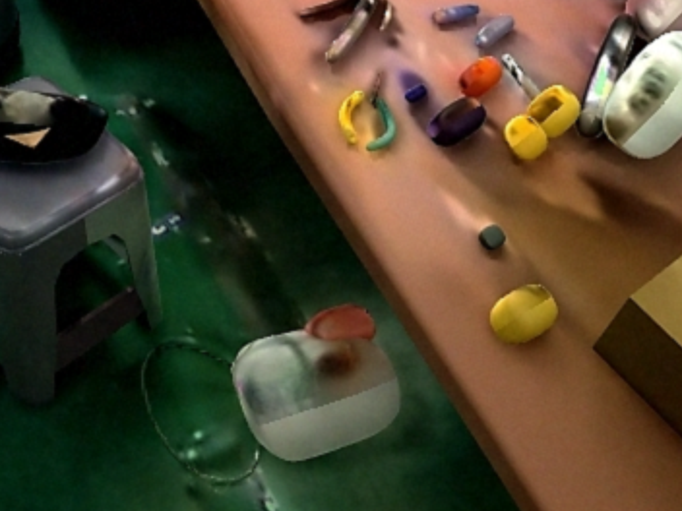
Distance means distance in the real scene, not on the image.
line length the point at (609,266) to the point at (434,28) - 0.54 m
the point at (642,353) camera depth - 1.43 m
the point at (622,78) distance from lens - 1.73 m
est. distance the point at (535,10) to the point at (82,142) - 0.84 m
